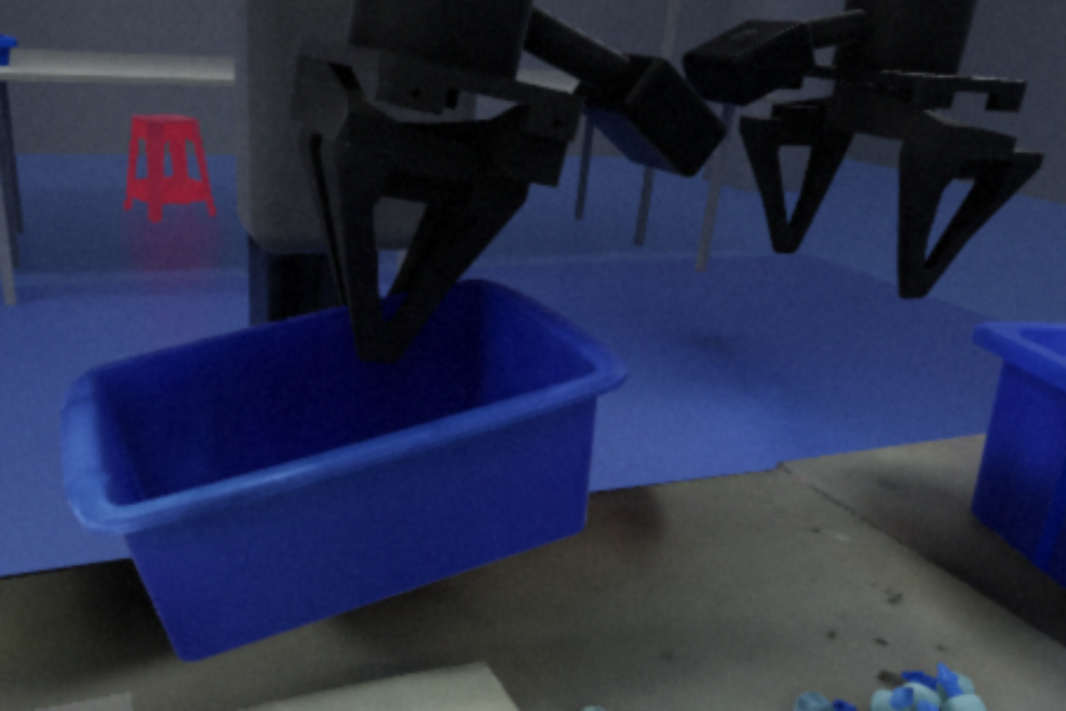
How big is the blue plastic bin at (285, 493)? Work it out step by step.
Actual size: about 14.9 cm
Edge pixels: (89, 532), (617, 356)
Size in pixels = sqrt((617 - 89)^2 + (532 - 356)^2) = 557 px
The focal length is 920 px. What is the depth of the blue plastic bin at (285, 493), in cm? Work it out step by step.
Depth = focal length * actual size / size in pixels = 920 * 14.9 / 557 = 24.6 cm
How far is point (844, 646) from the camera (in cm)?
36.6
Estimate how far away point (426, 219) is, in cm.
33.6
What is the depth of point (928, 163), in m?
0.40
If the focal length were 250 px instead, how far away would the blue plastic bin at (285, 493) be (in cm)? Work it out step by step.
Depth = focal length * actual size / size in pixels = 250 * 14.9 / 557 = 6.7 cm
